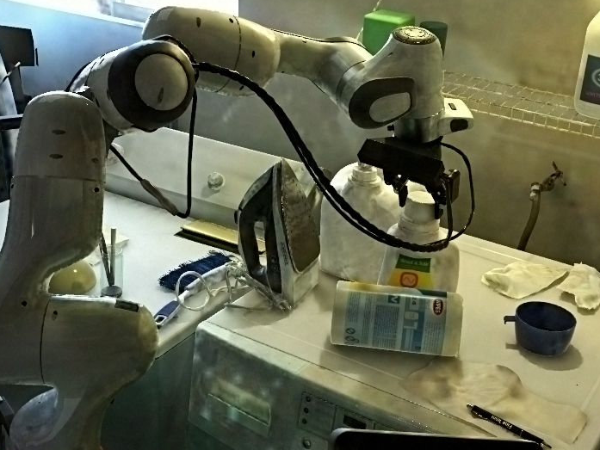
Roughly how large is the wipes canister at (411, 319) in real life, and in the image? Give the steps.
True size ≈ 21.4 cm
Edges: (332, 312), (462, 325)
Apparent size = √((462 - 332)² + (325 - 312)²) = 131 px
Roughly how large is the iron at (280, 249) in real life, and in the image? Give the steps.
True size ≈ 24.2 cm
Edges: (258, 177), (297, 303)
Apparent size = √((297 - 258)² + (303 - 177)²) = 132 px
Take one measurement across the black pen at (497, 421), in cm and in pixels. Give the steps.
True size ≈ 14.3 cm
Edges: (466, 406), (551, 449)
Apparent size = √((551 - 466)² + (449 - 406)²) = 95 px
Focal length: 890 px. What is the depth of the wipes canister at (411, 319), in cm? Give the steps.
Depth = focal length × true size / apparent size = 890 × 21.4 / 131 = 145.4 cm
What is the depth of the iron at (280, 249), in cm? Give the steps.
Depth = focal length × true size / apparent size = 890 × 24.2 / 132 = 163.2 cm
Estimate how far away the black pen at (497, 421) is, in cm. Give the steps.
Depth = focal length × true size / apparent size = 890 × 14.3 / 95 = 134.0 cm
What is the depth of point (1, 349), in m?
1.022
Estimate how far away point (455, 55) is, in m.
2.136
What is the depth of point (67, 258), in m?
1.057
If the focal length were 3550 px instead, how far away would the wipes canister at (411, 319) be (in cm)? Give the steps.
Depth = focal length × true size / apparent size = 3550 × 21.4 / 131 = 579.9 cm
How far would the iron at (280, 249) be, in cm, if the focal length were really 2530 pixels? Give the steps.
Depth = focal length × true size / apparent size = 2530 × 24.2 / 132 = 463.8 cm
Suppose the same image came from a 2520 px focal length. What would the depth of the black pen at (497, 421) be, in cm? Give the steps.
Depth = focal length × true size / apparent size = 2520 × 14.3 / 95 = 379.3 cm
